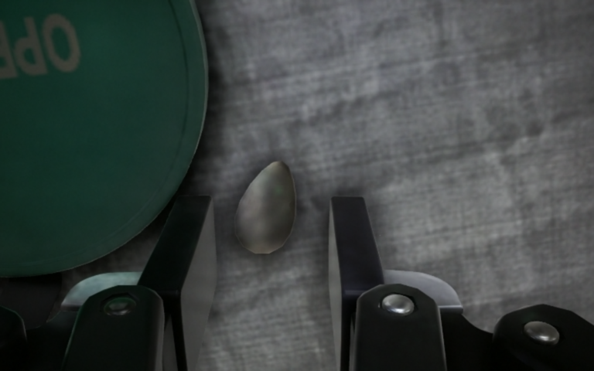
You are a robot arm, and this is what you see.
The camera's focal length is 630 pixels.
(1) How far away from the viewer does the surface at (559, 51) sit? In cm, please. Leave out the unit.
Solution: 12.3
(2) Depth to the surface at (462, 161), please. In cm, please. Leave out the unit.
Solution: 13.2
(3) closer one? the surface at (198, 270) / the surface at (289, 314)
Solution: surface at (198, 270)
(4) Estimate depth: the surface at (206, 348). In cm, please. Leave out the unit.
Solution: 15.0
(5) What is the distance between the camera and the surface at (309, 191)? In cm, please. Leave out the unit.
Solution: 13.4
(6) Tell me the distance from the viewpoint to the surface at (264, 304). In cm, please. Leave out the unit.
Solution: 14.5
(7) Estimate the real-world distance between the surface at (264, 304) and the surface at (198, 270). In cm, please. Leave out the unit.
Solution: 3.5
